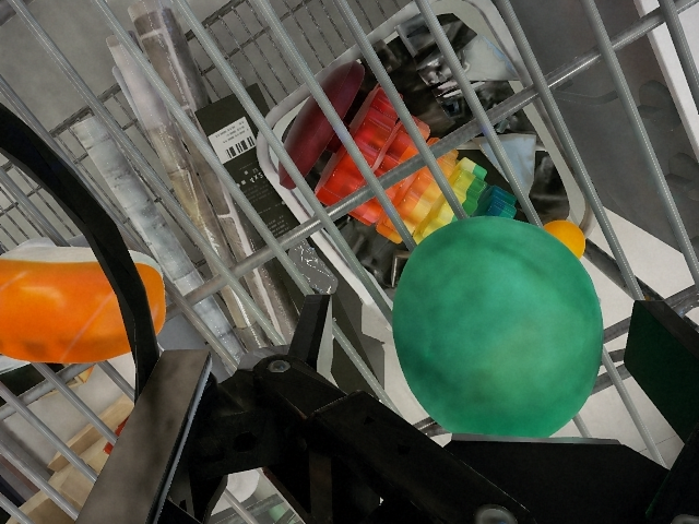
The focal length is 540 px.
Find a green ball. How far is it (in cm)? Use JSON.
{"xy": [516, 308], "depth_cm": 12.9}
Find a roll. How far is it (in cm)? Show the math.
Location: (130, 192)
Edges: (126, 212), (150, 197)
Apparent span = √((150 - 126)² + (212 - 197)²) = 28 px
True span ≈ 3.8 cm
Distance = focal length · true span / apparent span = 540 · 3.8 / 28 = 73.3 cm
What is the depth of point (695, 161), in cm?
48.4
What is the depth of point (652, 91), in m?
0.47
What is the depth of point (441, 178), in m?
0.17
